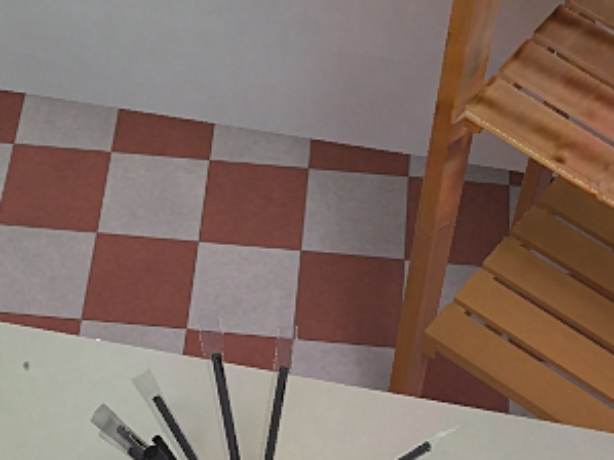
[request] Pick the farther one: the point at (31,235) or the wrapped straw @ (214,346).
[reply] the point at (31,235)
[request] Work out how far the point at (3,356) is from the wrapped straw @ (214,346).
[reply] 0.26 m
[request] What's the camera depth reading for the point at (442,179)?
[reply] 1.47 m
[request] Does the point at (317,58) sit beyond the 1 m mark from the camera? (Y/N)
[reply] Y
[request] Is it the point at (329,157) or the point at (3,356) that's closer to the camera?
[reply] the point at (3,356)
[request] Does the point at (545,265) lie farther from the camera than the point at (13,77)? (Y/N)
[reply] N
